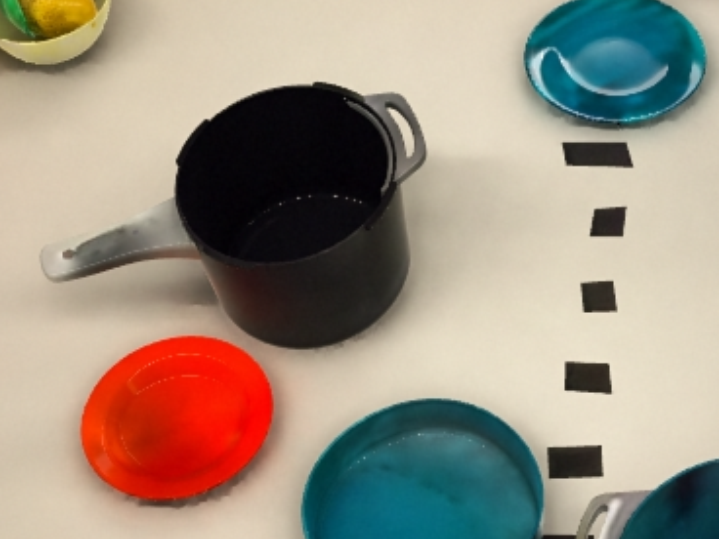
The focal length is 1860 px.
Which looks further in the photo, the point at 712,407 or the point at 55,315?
the point at 55,315

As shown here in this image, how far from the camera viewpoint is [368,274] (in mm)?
932

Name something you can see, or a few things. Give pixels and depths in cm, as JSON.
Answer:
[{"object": "black pot", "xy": [282, 207], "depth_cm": 102.5}, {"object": "shiny teal disc", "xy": [653, 65], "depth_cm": 105.1}, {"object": "yellow toy food", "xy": [28, 0], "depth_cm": 109.6}, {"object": "small red plate", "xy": [211, 428], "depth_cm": 94.4}, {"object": "teal frying pan", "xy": [446, 534], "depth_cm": 88.8}]

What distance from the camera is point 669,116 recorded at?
103.2cm

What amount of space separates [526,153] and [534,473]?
22.2cm

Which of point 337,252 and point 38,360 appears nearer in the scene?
point 337,252

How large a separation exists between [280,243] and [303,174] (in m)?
0.040

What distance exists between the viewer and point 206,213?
98.4 centimetres

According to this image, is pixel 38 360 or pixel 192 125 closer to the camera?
pixel 38 360

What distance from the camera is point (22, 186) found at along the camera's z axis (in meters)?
1.068

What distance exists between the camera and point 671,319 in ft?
3.108

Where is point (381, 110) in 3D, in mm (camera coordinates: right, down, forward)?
(11, -81, 947)

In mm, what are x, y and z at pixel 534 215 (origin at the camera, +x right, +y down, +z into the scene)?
(94, -29, 1002)

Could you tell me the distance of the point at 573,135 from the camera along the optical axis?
1.033 metres

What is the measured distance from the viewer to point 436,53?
1.087 m

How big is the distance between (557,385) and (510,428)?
2.19 inches

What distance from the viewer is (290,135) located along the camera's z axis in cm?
99.3

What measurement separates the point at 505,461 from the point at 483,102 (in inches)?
9.51
